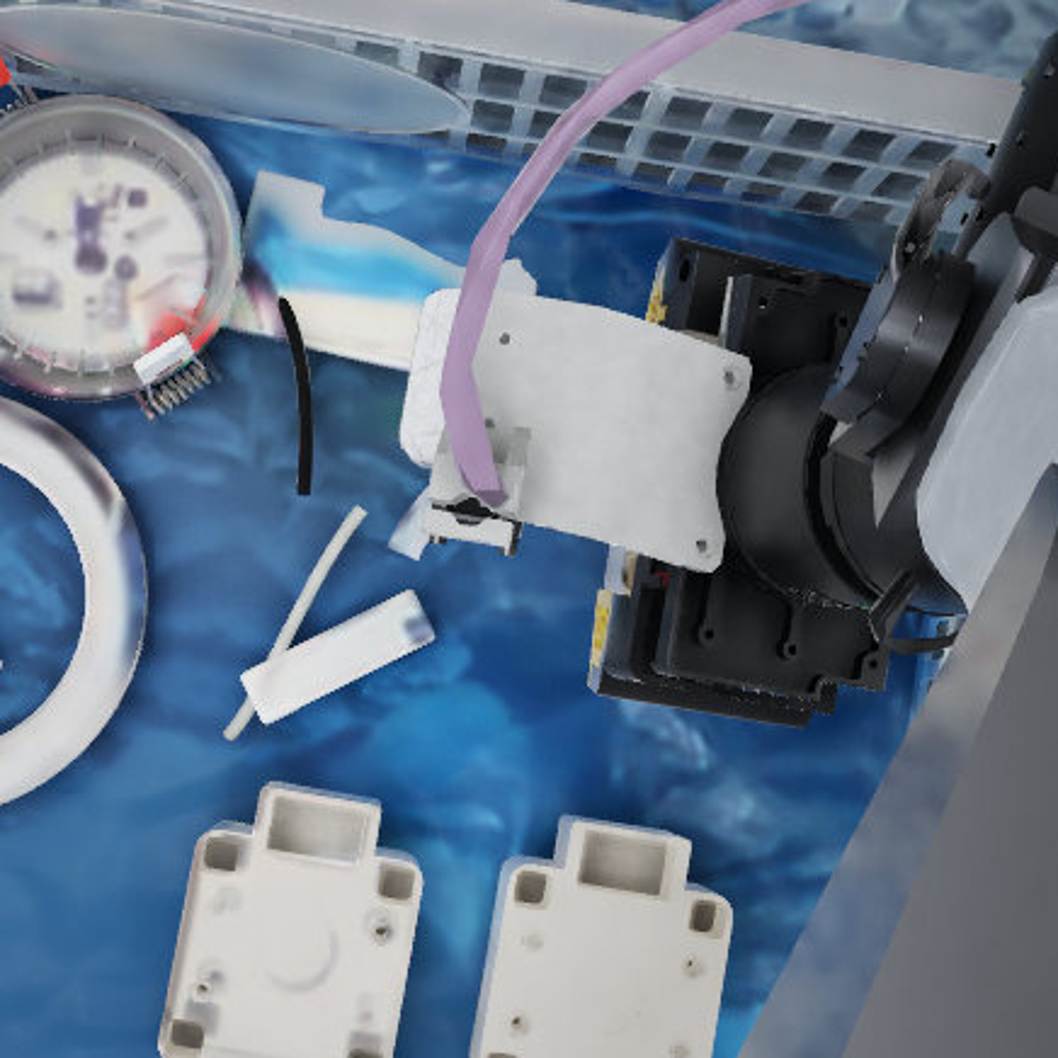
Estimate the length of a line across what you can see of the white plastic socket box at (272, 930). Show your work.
True span: about 6.1 cm
Endpoints: (182, 915), (409, 955)
Apparent span = sqrt((409 - 182)^2 + (955 - 915)^2) = 230 px
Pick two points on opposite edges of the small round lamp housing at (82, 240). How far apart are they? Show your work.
True span: about 8.9 cm
Endpoints: (54, 400), (108, 94)
Apparent span = sqrt((108 - 54)^2 + (400 - 94)^2) = 311 px
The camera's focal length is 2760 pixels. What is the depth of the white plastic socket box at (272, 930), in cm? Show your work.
Depth = focal length * true span / apparent span = 2760 * 6.1 / 230 = 73.2 cm
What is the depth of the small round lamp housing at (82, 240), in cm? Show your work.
Depth = focal length * true span / apparent span = 2760 * 8.9 / 311 = 79.0 cm
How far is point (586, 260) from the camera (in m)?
0.81
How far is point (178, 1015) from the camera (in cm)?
72.2
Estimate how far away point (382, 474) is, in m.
0.81
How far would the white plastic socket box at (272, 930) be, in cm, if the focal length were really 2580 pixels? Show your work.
Depth = focal length * true span / apparent span = 2580 * 6.1 / 230 = 68.4 cm
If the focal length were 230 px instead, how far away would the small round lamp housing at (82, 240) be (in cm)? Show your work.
Depth = focal length * true span / apparent span = 230 * 8.9 / 311 = 6.6 cm
